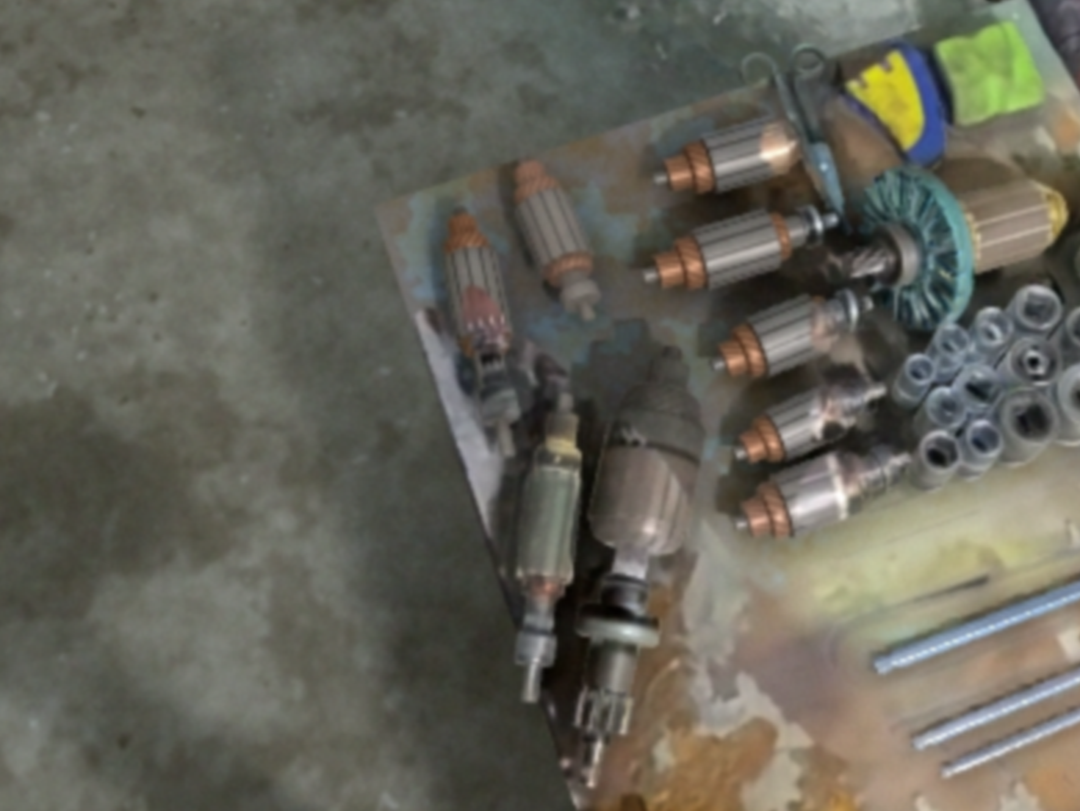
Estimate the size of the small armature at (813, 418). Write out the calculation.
Actual span ≈ 8.3 cm
Endpoints: (734, 454), (885, 386)
Span in the image = √((885 − 734)² + (454 − 386)²) = 166 px
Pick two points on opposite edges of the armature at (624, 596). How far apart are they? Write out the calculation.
Actual span ≈ 20.2 cm
Endpoints: (590, 785), (670, 346)
Span in the image = √((670 − 590)² + (785 − 346)²) = 446 px
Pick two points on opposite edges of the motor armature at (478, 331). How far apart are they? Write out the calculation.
Actual span ≈ 2.9 cm
Endpoints: (454, 336), (512, 326)
Span in the image = √((512 − 454)² + (336 − 326)²) = 59 px
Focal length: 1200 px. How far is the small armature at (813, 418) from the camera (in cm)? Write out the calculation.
Distance = focal length × actual span / span in the image = 1200 × 8.3 / 166 = 60.0 cm
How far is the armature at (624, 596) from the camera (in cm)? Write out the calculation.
Distance = focal length × actual span / span in the image = 1200 × 20.2 / 446 = 54.3 cm
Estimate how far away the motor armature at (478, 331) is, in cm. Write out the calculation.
Distance = focal length × actual span / span in the image = 1200 × 2.9 / 59 = 59.0 cm
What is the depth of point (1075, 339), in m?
0.585
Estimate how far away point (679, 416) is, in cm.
55.4
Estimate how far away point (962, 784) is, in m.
0.548
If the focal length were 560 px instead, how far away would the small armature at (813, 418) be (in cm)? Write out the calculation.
Distance = focal length × actual span / span in the image = 560 × 8.3 / 166 = 28.0 cm
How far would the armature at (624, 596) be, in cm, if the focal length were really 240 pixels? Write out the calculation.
Distance = focal length × actual span / span in the image = 240 × 20.2 / 446 = 10.9 cm
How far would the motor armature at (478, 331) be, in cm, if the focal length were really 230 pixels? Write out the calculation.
Distance = focal length × actual span / span in the image = 230 × 2.9 / 59 = 11.3 cm
